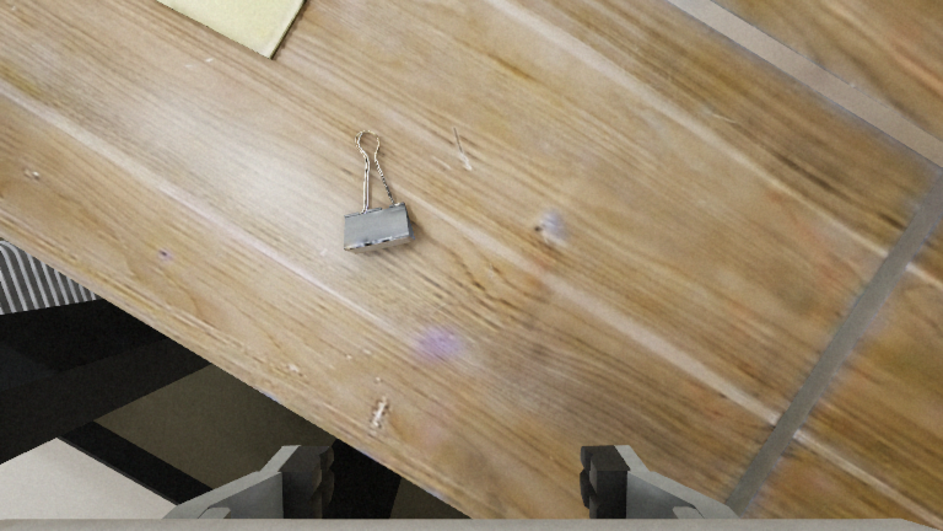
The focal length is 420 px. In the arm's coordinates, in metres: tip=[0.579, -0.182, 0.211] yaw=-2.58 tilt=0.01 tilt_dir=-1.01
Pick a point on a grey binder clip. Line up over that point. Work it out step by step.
Grey binder clip: at (384, 228)
Spot straight below the gripper: (466, 322)
Offset right in the image ~ -0.066 m
Offset up in the image ~ 0.081 m
Image right, in the arm's axes = (cos(yaw), sin(yaw)) = (cos(-2.58), sin(-2.58)) = (-0.846, -0.533)
Image up, in the arm's axes = (-sin(yaw), cos(yaw)) = (0.533, -0.846)
Move = offset right * image right + offset up * image up = -0.066 * (-0.846, -0.533) + 0.081 * (0.533, -0.846) = (0.099, -0.033) m
Goal = tip + move = (0.579, -0.182) + (0.099, -0.033) = (0.678, -0.215) m
Distance to move = sqrt(0.099**2 + (-0.033)**2) = 0.104 m
Lined up before moving (within 0.02 m)? 0.104 >= 0.02, so no
